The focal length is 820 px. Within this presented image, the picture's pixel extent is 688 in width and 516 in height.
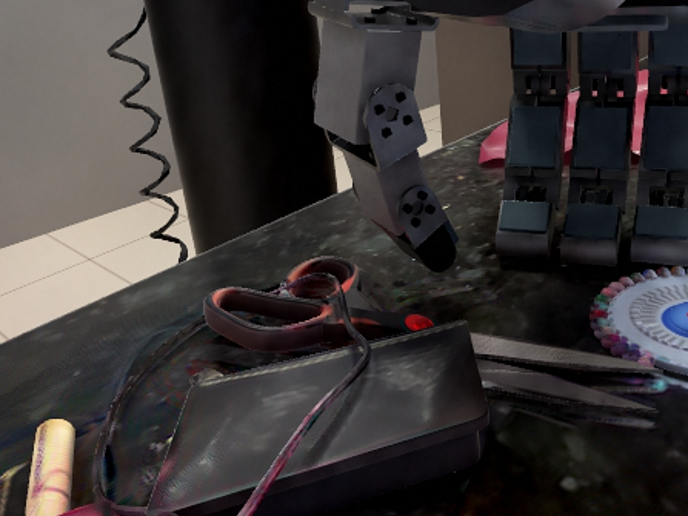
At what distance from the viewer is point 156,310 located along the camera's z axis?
389mm

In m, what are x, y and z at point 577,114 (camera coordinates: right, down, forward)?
(0.114, -0.070, 0.394)

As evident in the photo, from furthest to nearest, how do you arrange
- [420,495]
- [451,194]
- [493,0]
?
[451,194] > [420,495] > [493,0]

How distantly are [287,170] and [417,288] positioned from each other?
396 millimetres

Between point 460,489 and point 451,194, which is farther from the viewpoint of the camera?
point 451,194

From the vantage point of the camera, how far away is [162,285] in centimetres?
41.1

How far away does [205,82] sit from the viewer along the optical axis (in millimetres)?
711

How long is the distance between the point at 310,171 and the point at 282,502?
543mm

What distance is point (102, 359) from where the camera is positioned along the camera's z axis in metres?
0.354

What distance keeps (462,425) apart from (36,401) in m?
0.179

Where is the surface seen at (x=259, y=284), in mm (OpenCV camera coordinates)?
(-42, 13, 401)

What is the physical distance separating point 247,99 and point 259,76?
0.023 metres

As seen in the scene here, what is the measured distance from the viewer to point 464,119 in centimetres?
141.0

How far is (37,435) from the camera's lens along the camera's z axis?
0.960 ft

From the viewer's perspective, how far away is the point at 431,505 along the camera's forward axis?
0.842ft

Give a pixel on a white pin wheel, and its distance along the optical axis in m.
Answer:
[665, 308], 0.335 m

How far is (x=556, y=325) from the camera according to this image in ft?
1.114

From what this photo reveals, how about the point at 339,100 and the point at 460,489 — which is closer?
the point at 460,489

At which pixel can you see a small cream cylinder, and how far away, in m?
(60, 438), 0.288 m
